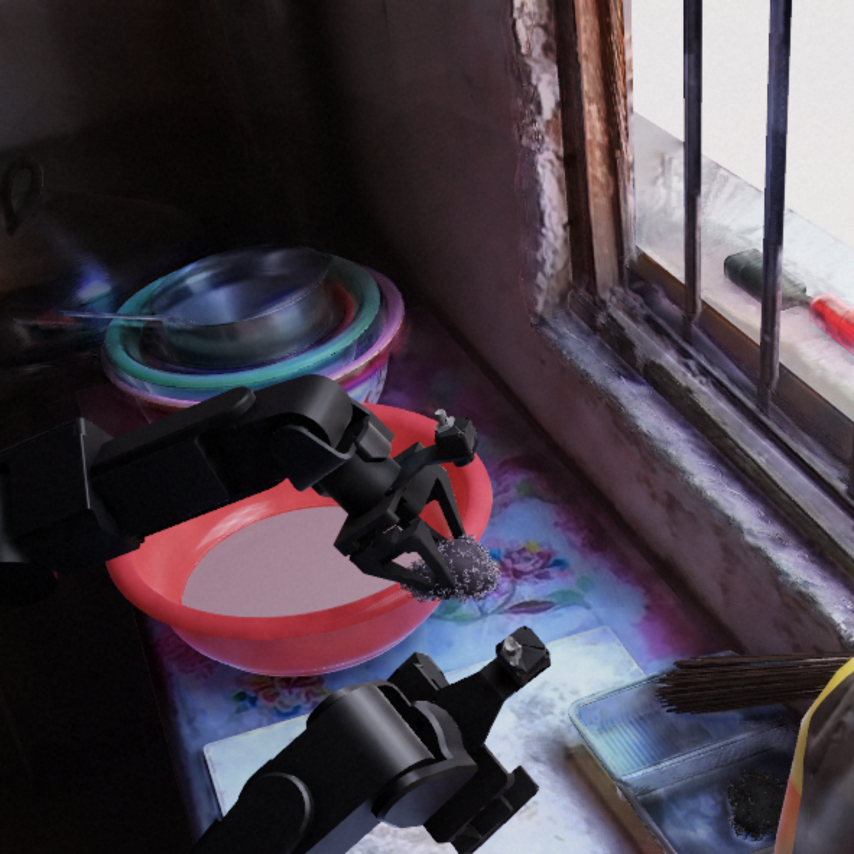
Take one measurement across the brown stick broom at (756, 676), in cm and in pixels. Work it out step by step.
Actual size ≈ 4.1 cm
Opposite edges: (754, 654), (759, 706)
Size in pixels = sqrt((759 - 754)^2 + (706 - 654)^2) = 52 px
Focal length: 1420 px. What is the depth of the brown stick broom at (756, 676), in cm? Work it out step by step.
Distance from the camera = focal length * actual size / size in pixels = 1420 * 4.1 / 52 = 112.0 cm
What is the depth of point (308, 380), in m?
1.130
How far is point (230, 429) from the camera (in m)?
1.125
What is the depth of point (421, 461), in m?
1.112
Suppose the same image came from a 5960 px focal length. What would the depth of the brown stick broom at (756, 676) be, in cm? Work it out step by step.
Distance from the camera = focal length * actual size / size in pixels = 5960 * 4.1 / 52 = 469.9 cm
